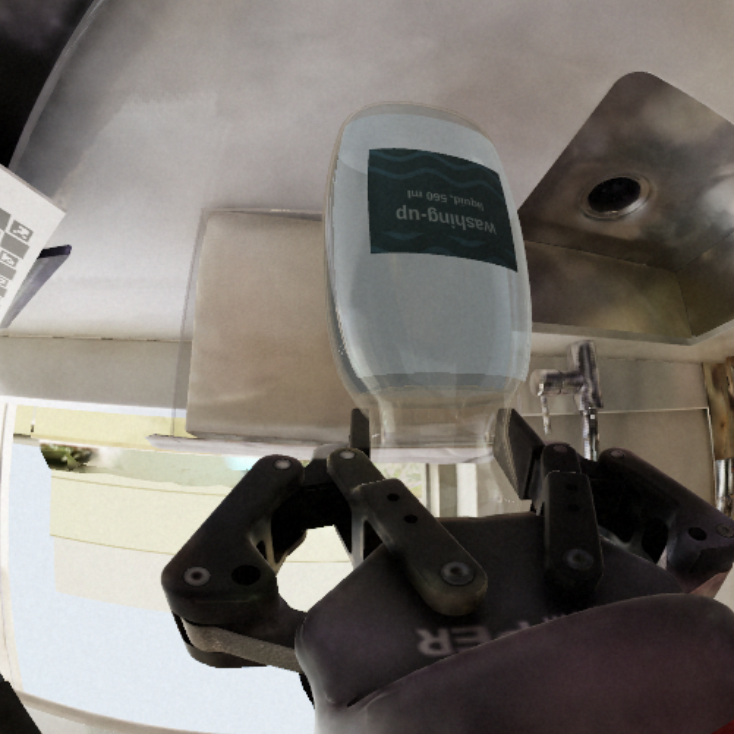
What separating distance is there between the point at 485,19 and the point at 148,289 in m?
0.416

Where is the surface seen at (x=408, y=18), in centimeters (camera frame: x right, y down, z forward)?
(2.1, -16.7, 15.3)

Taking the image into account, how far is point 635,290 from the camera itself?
0.639 metres

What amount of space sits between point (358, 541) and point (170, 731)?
763 mm

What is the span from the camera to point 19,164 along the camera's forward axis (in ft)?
0.681

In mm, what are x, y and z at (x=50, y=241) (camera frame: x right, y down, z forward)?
(-299, -118, 307)

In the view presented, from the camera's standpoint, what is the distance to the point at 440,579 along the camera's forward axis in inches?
2.62

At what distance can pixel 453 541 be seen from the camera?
3.03 inches

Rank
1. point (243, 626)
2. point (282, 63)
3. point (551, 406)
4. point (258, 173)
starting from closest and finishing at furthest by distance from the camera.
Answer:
point (243, 626) < point (282, 63) < point (258, 173) < point (551, 406)

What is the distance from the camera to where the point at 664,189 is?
47.9 cm

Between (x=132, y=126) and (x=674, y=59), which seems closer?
(x=674, y=59)

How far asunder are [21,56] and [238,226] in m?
0.216

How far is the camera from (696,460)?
72.3cm

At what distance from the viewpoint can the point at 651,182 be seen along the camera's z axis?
0.470 meters

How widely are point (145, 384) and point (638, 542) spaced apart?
61.1 centimetres

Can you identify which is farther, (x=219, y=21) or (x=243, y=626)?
(x=219, y=21)

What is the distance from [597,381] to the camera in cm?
59.3
